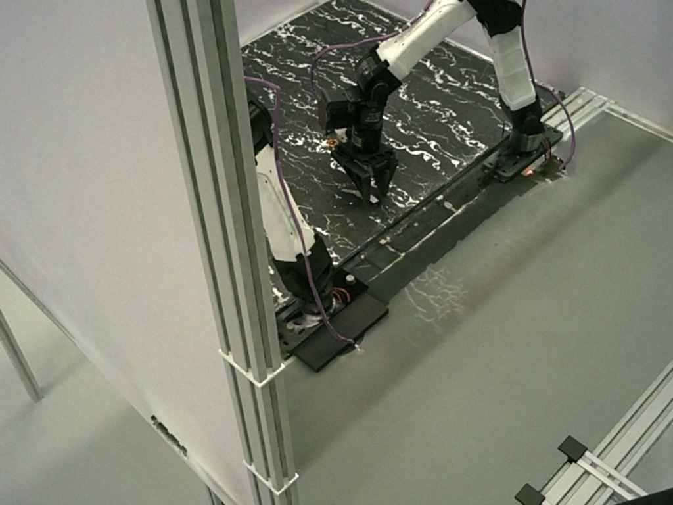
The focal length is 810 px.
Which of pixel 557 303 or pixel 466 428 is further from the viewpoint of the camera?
pixel 557 303

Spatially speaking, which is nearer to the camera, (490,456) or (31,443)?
(490,456)

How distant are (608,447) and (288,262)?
0.583 metres

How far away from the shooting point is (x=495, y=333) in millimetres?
1411

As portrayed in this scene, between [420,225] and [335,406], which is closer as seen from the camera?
[335,406]

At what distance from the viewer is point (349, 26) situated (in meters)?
2.110

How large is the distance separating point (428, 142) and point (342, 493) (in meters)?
0.844

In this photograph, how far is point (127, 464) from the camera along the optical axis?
2102 mm

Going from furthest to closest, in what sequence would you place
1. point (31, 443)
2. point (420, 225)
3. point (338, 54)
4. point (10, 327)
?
point (10, 327) → point (31, 443) → point (338, 54) → point (420, 225)

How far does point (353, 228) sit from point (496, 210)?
289 mm

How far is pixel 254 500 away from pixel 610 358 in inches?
26.14

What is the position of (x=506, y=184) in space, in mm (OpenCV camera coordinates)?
(350, -140, 1674)

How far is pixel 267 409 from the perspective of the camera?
0.830m

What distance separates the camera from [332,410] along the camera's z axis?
51.63 inches

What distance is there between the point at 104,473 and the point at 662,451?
4.707 feet

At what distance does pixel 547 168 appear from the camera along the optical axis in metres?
1.715

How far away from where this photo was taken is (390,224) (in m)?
1.604

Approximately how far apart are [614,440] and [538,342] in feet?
0.671

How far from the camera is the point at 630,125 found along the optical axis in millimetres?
1796

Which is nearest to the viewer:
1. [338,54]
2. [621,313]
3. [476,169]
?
[621,313]

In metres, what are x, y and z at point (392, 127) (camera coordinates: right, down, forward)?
(0.124, -0.278, 1.813)

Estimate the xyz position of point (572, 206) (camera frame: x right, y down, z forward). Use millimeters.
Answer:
(472, -93, 1624)

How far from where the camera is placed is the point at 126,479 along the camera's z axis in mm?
2072
